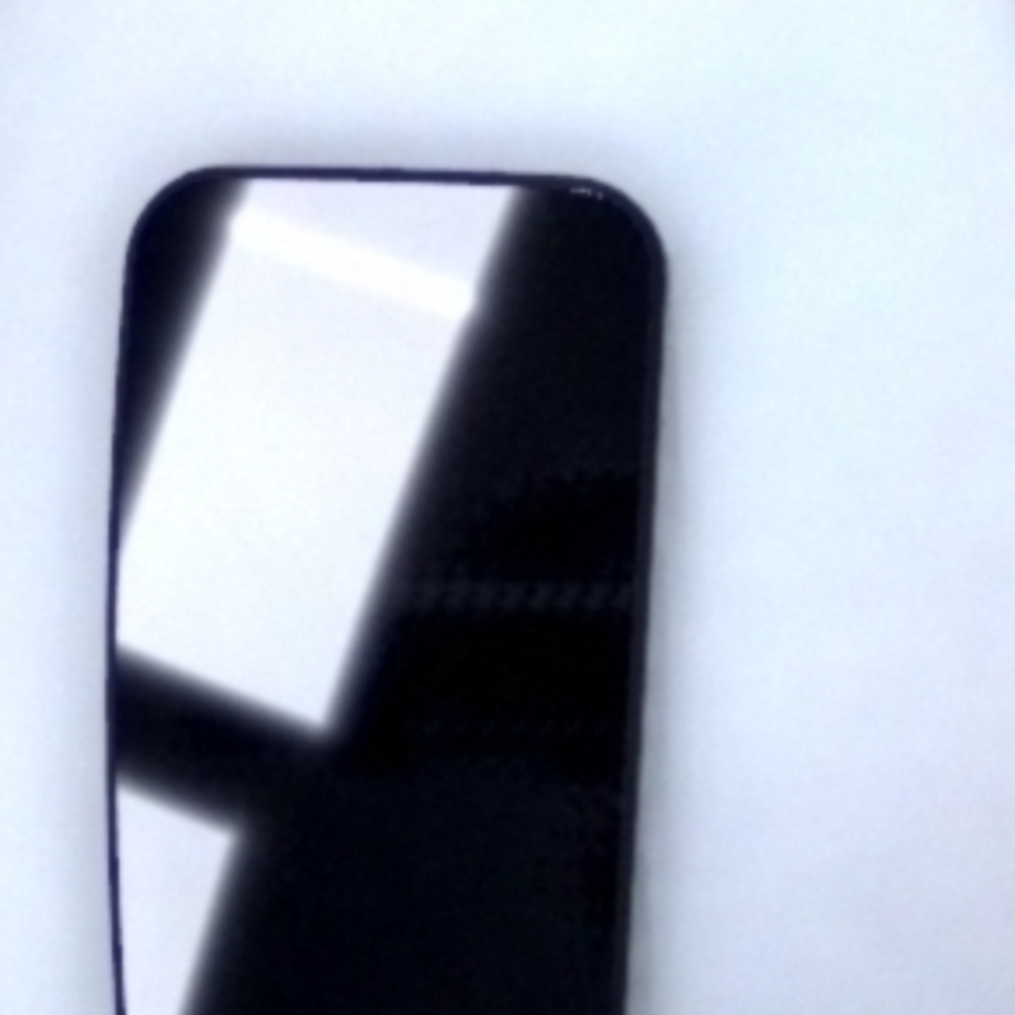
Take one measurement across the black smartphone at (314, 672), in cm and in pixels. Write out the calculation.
Real span ~ 7.1 cm
Edge pixels: (105, 661), (646, 690)
Span in pixels = sqrt((646 - 105)**2 + (690 - 661)**2) = 542 px
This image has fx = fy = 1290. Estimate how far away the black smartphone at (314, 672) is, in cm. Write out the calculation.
Depth = focal length * real span / span in pixels = 1290 * 7.1 / 542 = 16.9 cm
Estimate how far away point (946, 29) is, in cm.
17.0
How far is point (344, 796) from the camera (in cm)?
15.9
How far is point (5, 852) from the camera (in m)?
0.169
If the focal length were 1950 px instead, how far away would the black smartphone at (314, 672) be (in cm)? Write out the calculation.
Depth = focal length * real span / span in pixels = 1950 * 7.1 / 542 = 25.5 cm
